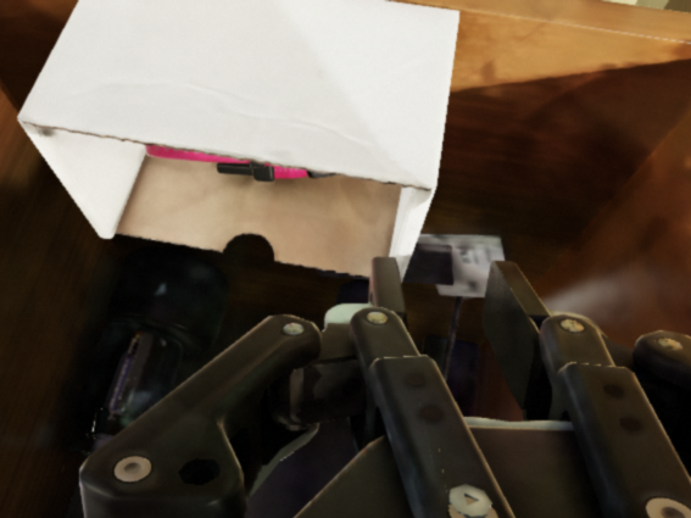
the surface at <60, 391> left or right of hand: Left
offset from gripper axis to the surface at <338, 14>: Left: 3.2 centimetres, then up: 7.4 centimetres
the surface at <60, 391> depth: 44.5 centimetres
